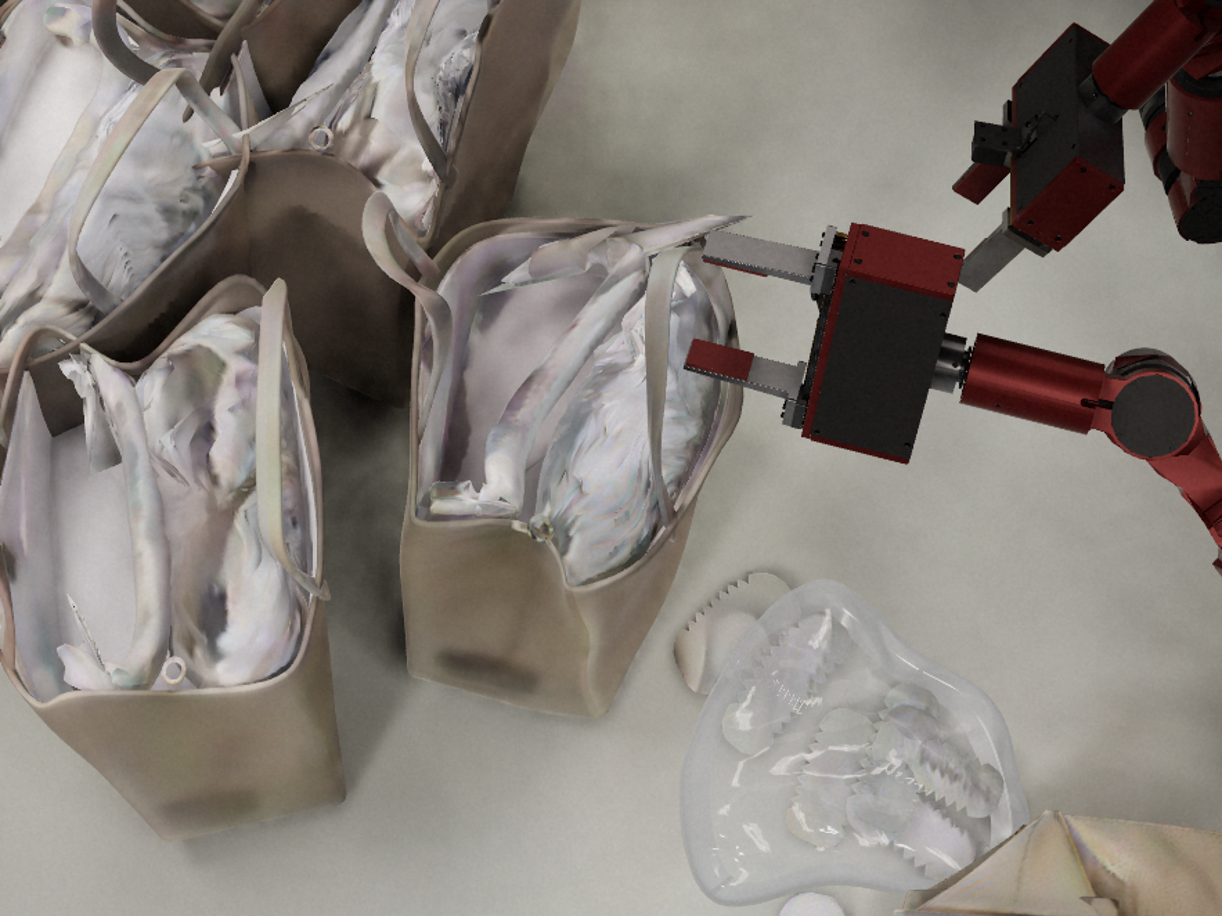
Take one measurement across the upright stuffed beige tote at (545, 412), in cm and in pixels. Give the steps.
True size ≈ 37.5 cm
Opposite edges: (526, 709), (559, 217)
Size in the image = √((559 - 526)² + (709 - 217)²) = 493 px
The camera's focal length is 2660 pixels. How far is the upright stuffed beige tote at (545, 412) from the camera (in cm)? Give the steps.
Depth = focal length · true size / size in the image = 2660 · 37.5 / 493 = 202.3 cm
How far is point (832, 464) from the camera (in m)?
2.142
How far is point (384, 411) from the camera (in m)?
2.135
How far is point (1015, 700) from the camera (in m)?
2.074
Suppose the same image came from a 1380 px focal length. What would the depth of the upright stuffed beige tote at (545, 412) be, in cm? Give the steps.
Depth = focal length · true size / size in the image = 1380 · 37.5 / 493 = 105.0 cm
